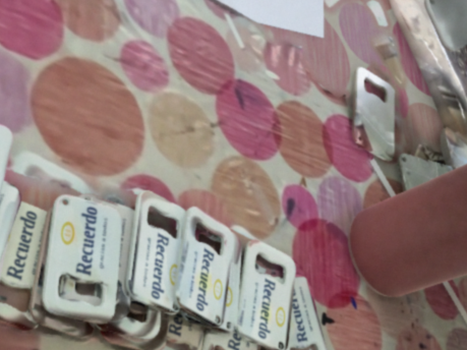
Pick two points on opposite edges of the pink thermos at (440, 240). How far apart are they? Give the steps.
Actual span: about 7.3 cm
Edge pixels: (416, 186), (456, 277)
Span in the image = sqrt((456 - 416)^2 + (277 - 186)^2) = 99 px
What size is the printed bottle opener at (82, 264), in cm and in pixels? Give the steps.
Actual span: about 7.5 cm
Edge pixels: (75, 319), (91, 200)
Span in the image = sqrt((91 - 75)^2 + (319 - 200)^2) = 120 px
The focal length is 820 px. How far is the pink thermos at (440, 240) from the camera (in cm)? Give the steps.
Depth = focal length * actual span / span in the image = 820 * 7.3 / 99 = 60.5 cm
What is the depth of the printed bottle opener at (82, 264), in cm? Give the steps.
Depth = focal length * actual span / span in the image = 820 * 7.5 / 120 = 51.2 cm
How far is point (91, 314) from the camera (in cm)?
47.3
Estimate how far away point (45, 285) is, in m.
0.466
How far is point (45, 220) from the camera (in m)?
0.491
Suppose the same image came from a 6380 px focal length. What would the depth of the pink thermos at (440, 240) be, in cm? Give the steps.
Depth = focal length * actual span / span in the image = 6380 * 7.3 / 99 = 470.4 cm
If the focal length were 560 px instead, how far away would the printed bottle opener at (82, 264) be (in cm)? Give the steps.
Depth = focal length * actual span / span in the image = 560 * 7.5 / 120 = 35.0 cm
